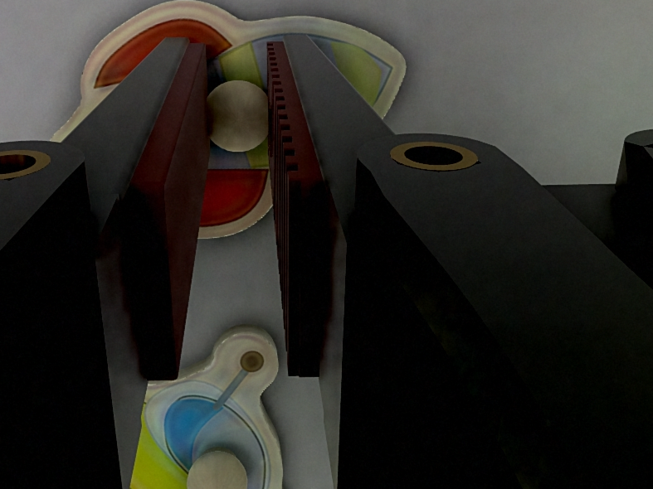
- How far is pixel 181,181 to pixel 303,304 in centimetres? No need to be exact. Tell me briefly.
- The segment joining pixel 181,181 and pixel 303,304 has a length of 2 cm.
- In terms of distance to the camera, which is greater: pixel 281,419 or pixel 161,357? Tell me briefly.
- Seen from the camera, of pixel 281,419 and pixel 161,357 the further one is pixel 281,419.
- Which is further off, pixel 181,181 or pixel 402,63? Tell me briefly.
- Between pixel 402,63 and pixel 181,181, the one that lies farther from the camera is pixel 402,63.
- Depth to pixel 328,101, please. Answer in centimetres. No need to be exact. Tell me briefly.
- The depth of pixel 328,101 is 8 cm.
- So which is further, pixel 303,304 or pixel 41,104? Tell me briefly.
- Of pixel 303,304 and pixel 41,104, the one sitting further away is pixel 41,104.
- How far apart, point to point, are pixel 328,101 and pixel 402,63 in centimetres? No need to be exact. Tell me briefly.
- The real-world distance between pixel 328,101 and pixel 402,63 is approximately 5 cm.
